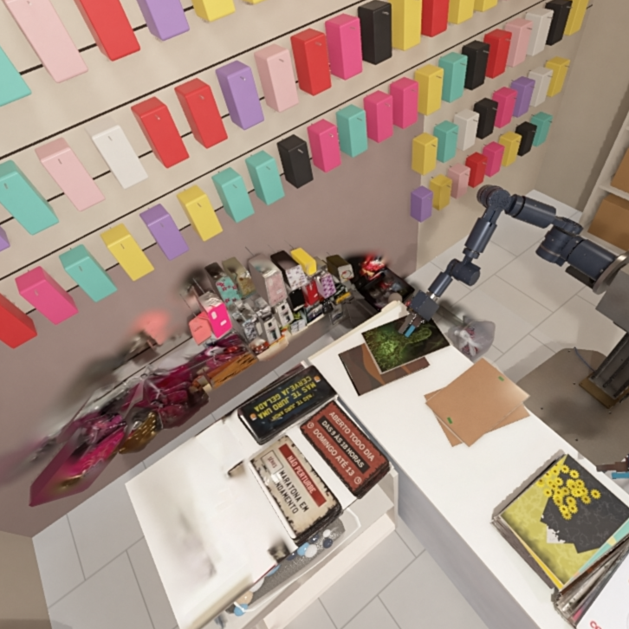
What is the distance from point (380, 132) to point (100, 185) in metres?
1.232

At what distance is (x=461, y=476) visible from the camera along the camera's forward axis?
123.7 centimetres

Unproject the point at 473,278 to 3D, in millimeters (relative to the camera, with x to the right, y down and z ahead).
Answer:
(578, -124, 1437)

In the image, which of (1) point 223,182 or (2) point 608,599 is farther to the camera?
(1) point 223,182

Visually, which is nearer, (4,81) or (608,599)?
(608,599)

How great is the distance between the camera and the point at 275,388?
153.7cm

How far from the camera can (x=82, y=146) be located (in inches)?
54.36

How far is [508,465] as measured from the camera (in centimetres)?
123.3

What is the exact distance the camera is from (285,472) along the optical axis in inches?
52.01

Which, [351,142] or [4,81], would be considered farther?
[351,142]

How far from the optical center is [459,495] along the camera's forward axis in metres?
1.206

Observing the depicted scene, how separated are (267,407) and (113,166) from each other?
3.166ft

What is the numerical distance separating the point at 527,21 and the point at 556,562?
2448mm

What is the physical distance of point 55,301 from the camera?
4.903ft

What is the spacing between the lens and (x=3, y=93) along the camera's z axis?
1.096 meters

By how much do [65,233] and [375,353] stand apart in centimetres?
122.8

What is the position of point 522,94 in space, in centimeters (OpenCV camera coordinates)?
(124.3, -129.7, 239.9)
